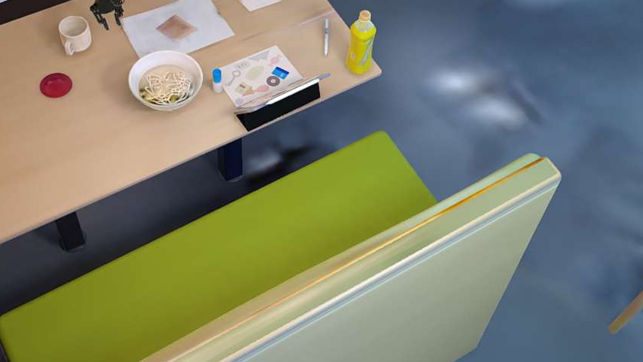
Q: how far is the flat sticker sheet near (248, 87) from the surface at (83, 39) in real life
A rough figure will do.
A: ~0.5 metres
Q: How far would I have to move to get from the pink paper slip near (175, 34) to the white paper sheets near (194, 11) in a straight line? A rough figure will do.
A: Roughly 0.1 metres.
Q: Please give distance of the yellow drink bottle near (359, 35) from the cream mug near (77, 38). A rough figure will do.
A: About 0.8 metres.
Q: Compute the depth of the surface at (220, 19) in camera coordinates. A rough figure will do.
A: The depth is 2.8 metres.
